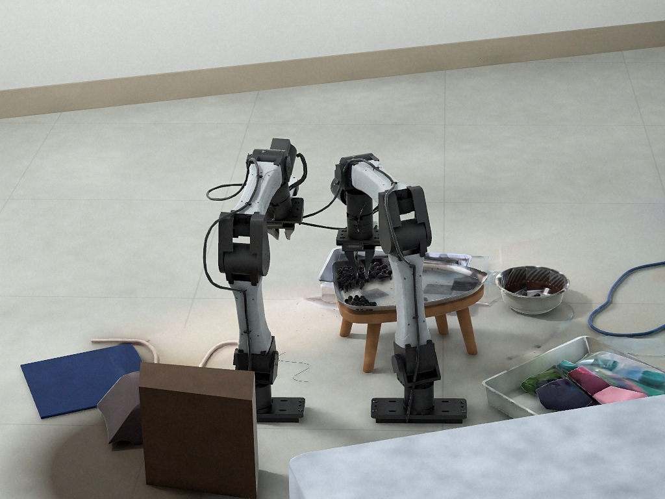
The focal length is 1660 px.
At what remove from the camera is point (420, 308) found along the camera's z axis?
3.391 metres

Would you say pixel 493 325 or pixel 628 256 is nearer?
pixel 493 325

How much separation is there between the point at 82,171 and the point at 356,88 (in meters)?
1.047

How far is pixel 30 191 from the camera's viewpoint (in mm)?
4626

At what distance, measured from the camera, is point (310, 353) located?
373.5 centimetres

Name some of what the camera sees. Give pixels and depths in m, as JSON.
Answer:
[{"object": "steel bowl", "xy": [514, 282], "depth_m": 3.979}, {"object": "brown carton", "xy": [184, 406], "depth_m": 3.152}, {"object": "dark purple packet", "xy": [565, 391], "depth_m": 3.496}, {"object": "steel tray", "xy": [443, 275], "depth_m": 3.721}, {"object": "dark pink block", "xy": [580, 377], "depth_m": 3.518}]

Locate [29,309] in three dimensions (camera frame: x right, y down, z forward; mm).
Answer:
(-723, 143, 3961)

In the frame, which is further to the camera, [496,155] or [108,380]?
[496,155]

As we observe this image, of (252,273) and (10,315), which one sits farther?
(10,315)

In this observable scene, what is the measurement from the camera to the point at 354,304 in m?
3.568

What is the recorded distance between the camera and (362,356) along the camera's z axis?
146.33 inches

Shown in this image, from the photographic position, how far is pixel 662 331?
3.797 meters

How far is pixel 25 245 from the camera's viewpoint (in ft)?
14.107

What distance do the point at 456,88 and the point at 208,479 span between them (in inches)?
95.69

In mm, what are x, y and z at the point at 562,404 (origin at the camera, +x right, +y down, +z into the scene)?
(480, 323, 3461)

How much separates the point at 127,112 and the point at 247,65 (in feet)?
1.368

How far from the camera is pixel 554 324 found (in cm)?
383.9

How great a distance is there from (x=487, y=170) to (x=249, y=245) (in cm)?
156.6
